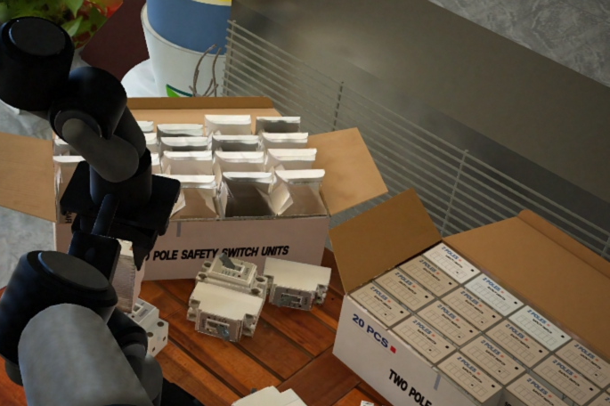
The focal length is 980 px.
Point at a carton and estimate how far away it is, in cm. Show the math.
Location: (508, 342)
Edge pixels: (494, 325), (539, 363)
Size in the image = sqrt((539 - 494)^2 + (363 - 325)^2) = 59 px
True size: about 6.2 cm
Depth = focal length * true size / size in the image = 980 * 6.2 / 59 = 103.0 cm
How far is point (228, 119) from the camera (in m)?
1.242
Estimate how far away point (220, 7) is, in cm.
171.8
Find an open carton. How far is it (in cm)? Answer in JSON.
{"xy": [304, 202], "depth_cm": 120.2}
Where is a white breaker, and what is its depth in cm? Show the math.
Location: (242, 280)
Edge pixels: (202, 266), (266, 290)
Size in the image = sqrt((266 - 202)^2 + (290 - 266)^2) = 68 px
True size: about 8.0 cm
Depth = focal length * true size / size in the image = 980 * 8.0 / 68 = 115.3 cm
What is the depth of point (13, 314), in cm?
57.1
